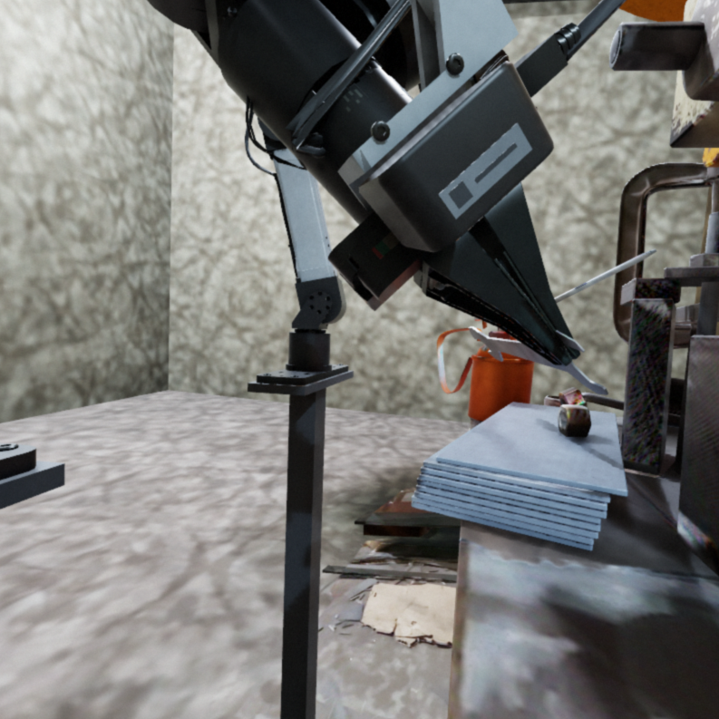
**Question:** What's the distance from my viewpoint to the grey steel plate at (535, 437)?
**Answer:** 9.8 inches

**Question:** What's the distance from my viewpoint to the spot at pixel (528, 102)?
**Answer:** 3.4 inches

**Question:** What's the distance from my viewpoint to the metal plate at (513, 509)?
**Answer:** 7.5 inches

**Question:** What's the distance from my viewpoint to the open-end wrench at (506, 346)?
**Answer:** 10.2 inches

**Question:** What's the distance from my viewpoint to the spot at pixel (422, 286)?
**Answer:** 7.9 inches

